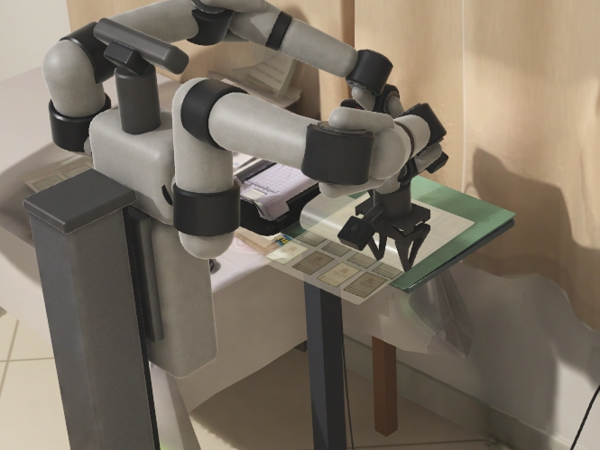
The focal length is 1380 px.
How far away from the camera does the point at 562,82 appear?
2734 mm

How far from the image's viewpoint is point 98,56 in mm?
2052

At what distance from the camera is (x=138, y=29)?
2.109m

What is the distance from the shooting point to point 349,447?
3370 mm

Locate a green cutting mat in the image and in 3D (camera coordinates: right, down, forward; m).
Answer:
(488,213), at (0.331, -0.021, 2.427)

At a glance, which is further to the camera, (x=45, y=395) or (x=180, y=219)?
(x=45, y=395)

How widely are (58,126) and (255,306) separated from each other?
0.842 meters

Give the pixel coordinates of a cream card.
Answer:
(316, 258)

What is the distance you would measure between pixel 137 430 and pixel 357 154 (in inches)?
27.60

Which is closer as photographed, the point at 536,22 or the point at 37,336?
the point at 536,22

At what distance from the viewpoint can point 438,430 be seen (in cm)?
340.9

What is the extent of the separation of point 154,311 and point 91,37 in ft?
1.389

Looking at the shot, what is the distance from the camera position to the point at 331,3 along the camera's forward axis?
3.049 meters

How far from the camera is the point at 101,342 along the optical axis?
2059 millimetres

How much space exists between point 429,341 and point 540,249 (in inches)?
12.48

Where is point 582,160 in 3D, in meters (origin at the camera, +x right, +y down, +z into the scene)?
(0.553, -0.127, 2.708)

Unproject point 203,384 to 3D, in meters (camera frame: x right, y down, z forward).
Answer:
(-0.196, 0.324, 2.800)

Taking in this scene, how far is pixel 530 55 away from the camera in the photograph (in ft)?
8.954

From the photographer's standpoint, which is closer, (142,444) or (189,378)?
(142,444)
